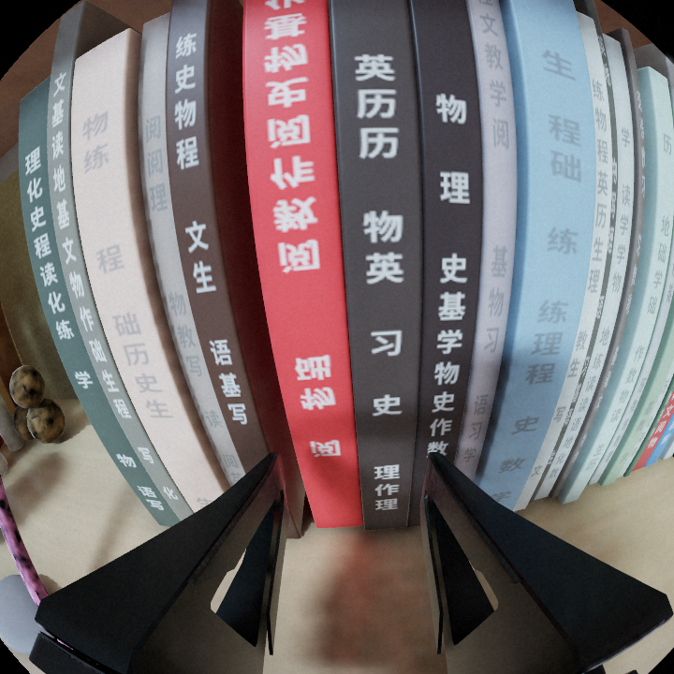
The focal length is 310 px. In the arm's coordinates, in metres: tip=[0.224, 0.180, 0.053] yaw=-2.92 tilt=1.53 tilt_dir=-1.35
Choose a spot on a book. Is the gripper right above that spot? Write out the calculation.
Book: pixel (388, 205)
Where the gripper would land: (362, 561)
Offset right in the image ≈ 0.014 m
Offset up in the image ≈ 0.018 m
Image right, in the arm's axes = (cos(yaw), sin(yaw)) = (cos(-2.92), sin(-2.92)) = (-0.976, -0.220)
Image up, in the arm's axes = (-sin(yaw), cos(yaw)) = (0.220, -0.976)
Move = offset right × image right + offset up × image up = 0.014 × (-0.976, -0.220) + 0.018 × (0.220, -0.976) = (-0.010, -0.021) m
New position = tip + move = (0.224, 0.180) + (-0.010, -0.021) = (0.214, 0.159) m
Length of the move = √((-0.010)² + (-0.021)²) = 0.023 m
Lined up (within 0.02 m)? 0.023 ≥ 0.02, so no
